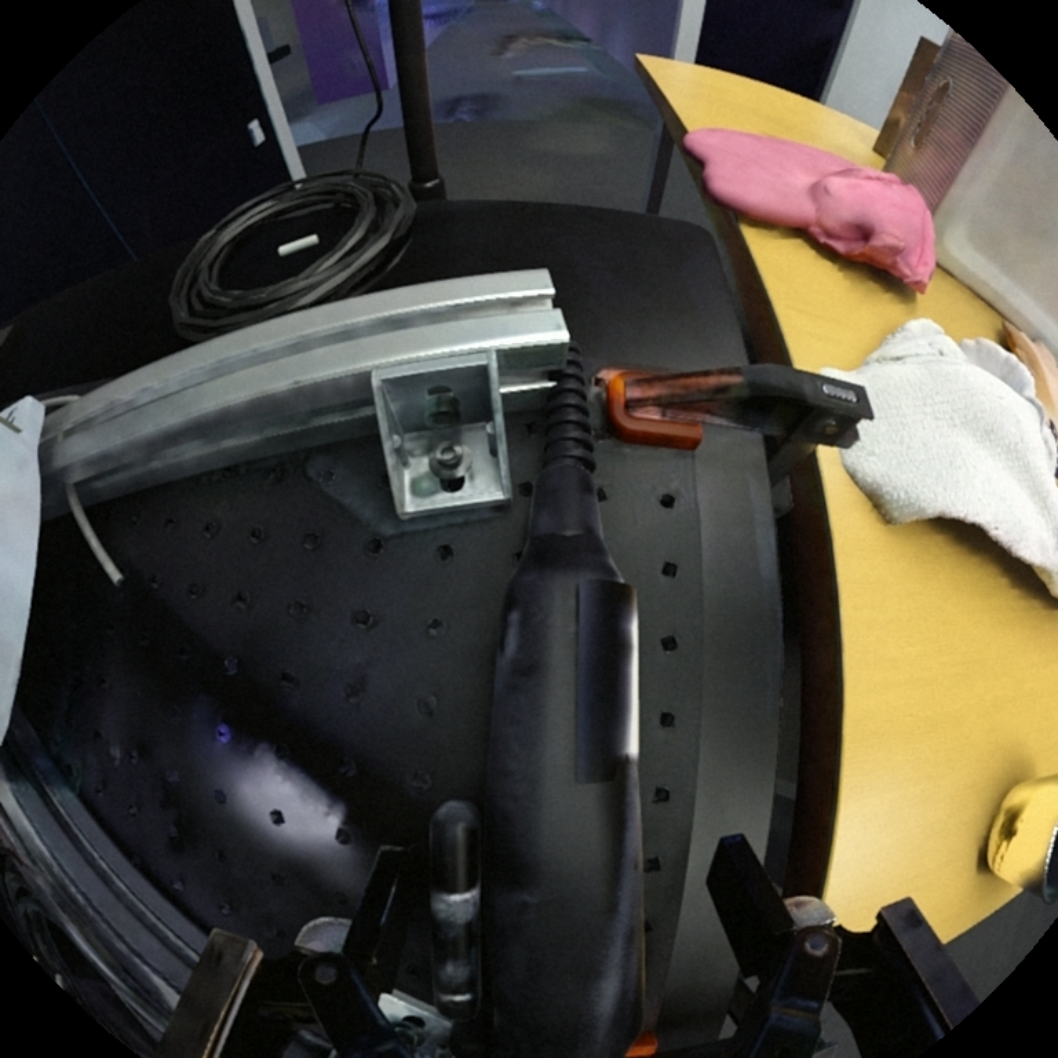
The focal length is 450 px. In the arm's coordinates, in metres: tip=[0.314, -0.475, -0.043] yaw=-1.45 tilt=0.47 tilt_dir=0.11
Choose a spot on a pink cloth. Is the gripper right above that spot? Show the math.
Pink cloth: at (745, 185)
Going straight down, the gripper lands at: (562, 837)
Offset right in the picture: about 0.154 m
Offset up in the picture: about 0.374 m
Picture right, in the arm's axes = (cos(yaw), sin(yaw)) = (cos(-1.45), sin(-1.45)) = (0.121, -0.993)
Picture up, in the arm's axes = (-sin(yaw), cos(yaw)) = (0.993, 0.121)
Move = offset right * picture right + offset up * picture up = 0.154 * (0.121, -0.993) + 0.374 * (0.993, 0.121) = (0.390, -0.108) m
New position = tip + move = (0.314, -0.475) + (0.390, -0.108) = (0.704, -0.583) m
Length of the move = sqrt(0.390^2 + (-0.108)^2) = 0.405 m
Lined up (within 0.02 m)? 0.405 >= 0.02, so no
